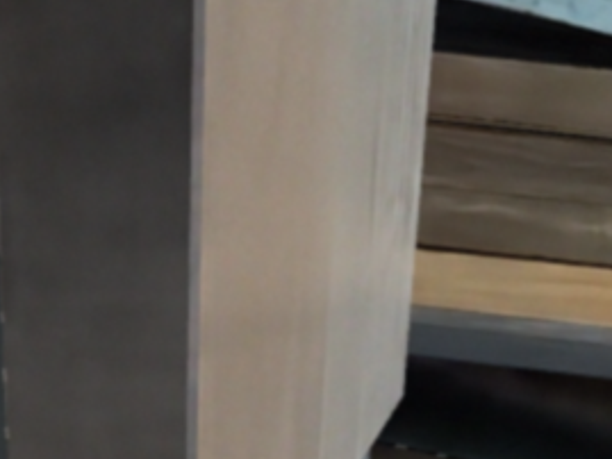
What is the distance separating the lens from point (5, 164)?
0.460 feet

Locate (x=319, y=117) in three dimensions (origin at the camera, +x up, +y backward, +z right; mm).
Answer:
(18, -171, 2)

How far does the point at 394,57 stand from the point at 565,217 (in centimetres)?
42.9

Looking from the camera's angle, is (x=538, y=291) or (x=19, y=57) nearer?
(x=19, y=57)

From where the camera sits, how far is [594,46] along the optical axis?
72.6cm

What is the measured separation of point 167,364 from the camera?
0.139 m

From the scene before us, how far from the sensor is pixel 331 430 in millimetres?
204

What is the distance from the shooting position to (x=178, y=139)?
0.427 feet

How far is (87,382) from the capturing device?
145mm

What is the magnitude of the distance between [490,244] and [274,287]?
0.465 metres

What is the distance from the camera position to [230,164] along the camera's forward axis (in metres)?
0.139

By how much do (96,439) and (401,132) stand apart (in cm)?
10.3

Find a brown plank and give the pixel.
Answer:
(526, 167)

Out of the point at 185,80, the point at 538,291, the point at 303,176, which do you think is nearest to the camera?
the point at 185,80

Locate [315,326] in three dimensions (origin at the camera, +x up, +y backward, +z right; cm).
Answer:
(-1.7, -18.5, 0.2)

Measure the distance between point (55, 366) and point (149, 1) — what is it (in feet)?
0.175

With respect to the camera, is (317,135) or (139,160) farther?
(317,135)

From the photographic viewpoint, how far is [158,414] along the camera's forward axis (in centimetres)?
14.2
